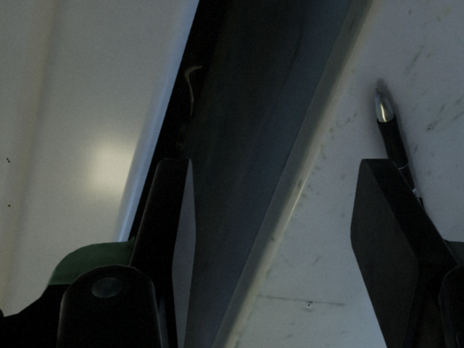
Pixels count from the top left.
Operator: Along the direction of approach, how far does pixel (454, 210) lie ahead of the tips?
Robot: roughly 19 centimeters
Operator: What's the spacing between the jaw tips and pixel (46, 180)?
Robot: roughly 14 centimeters
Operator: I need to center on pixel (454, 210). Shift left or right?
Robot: right
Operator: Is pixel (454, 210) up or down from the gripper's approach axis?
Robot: down
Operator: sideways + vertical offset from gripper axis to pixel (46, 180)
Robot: left by 9 centimeters; down by 5 centimeters
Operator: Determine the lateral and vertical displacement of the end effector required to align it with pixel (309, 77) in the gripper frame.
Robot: right by 4 centimeters; down by 5 centimeters
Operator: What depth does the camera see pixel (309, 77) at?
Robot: roughly 35 centimeters
